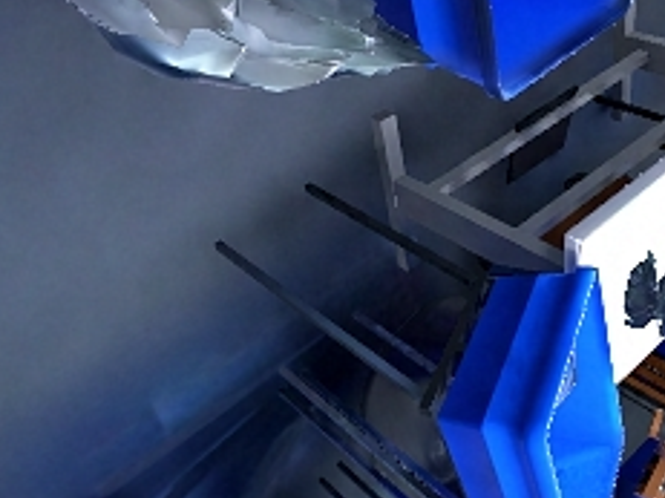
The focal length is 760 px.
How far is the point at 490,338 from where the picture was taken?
1.325 m

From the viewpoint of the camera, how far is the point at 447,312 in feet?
7.502

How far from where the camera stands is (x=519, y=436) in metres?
1.143

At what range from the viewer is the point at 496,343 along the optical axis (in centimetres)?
130.7

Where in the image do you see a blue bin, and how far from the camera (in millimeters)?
(513, 375), 1232 millimeters

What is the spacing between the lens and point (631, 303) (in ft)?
5.160

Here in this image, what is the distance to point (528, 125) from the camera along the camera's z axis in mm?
2124

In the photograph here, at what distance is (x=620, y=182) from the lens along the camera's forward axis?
2.382m

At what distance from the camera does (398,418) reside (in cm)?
217.8

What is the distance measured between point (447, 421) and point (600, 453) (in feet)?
2.006

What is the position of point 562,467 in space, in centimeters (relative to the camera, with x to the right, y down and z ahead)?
(52.3, 49.0, 163.7)

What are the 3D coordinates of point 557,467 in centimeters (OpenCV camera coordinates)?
(51.1, 49.1, 164.1)
